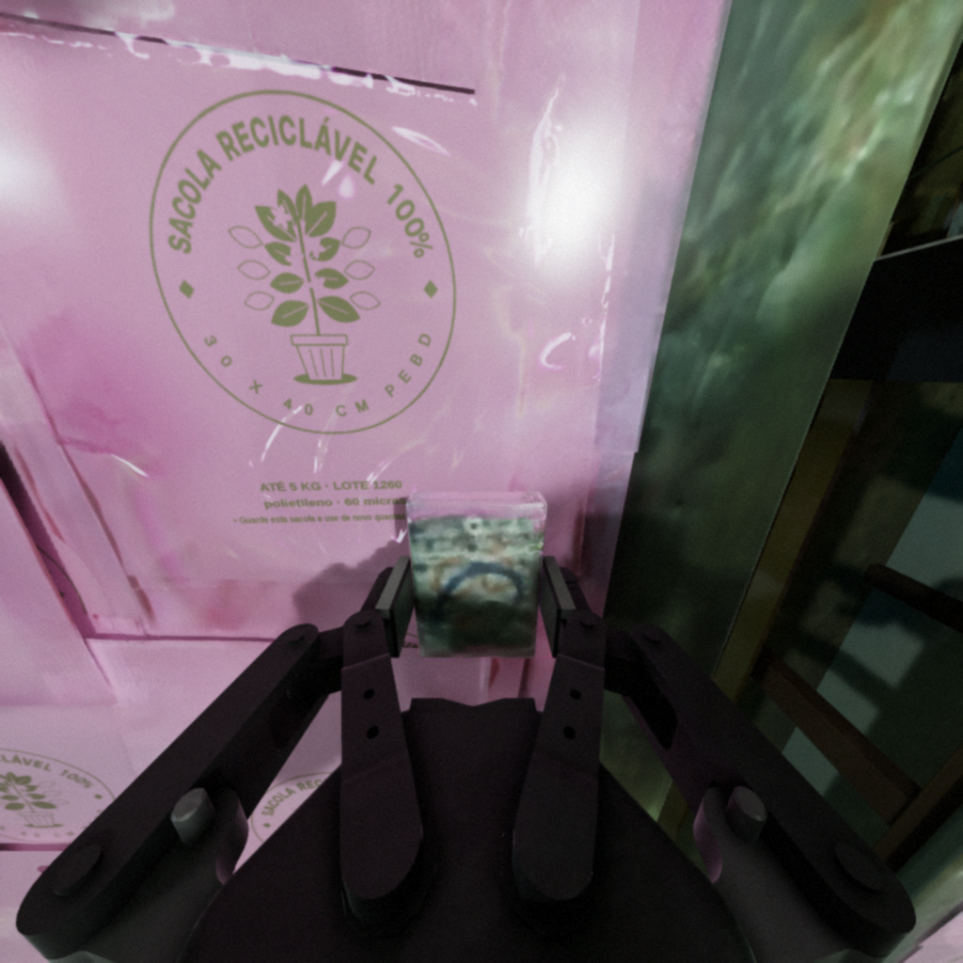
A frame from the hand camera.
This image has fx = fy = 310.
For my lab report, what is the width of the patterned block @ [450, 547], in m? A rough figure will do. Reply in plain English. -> Approximately 0.06m.
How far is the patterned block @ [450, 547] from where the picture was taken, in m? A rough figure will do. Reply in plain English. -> Somewhere near 0.13m.
